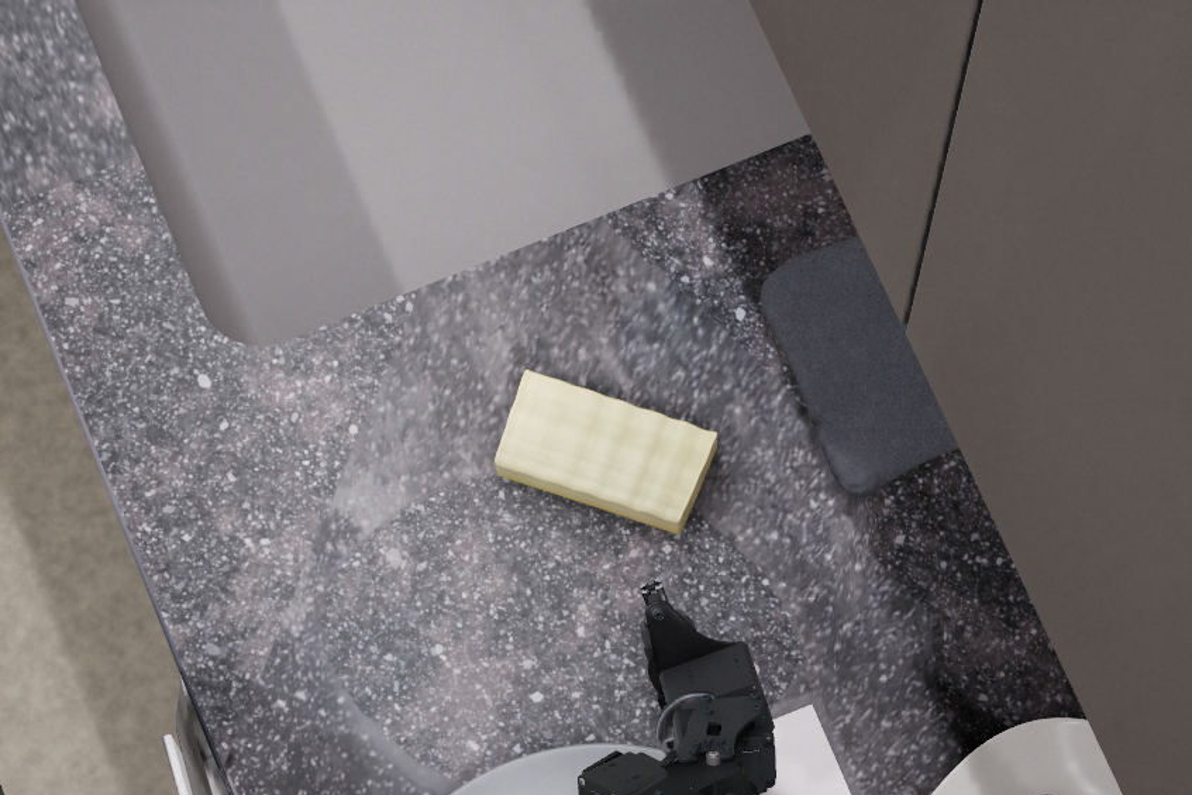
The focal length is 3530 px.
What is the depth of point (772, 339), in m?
1.93
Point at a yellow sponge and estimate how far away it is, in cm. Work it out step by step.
Position in the image: (600, 444)
Edge pixels: (507, 420), (701, 484)
Size in pixels = sqrt((701 - 507)^2 + (484 - 420)^2) = 204 px
Actual size: about 10.9 cm
Depth = focal length * actual size / size in pixels = 3530 * 10.9 / 204 = 188.6 cm
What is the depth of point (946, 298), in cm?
124.7
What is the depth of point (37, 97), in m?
1.96
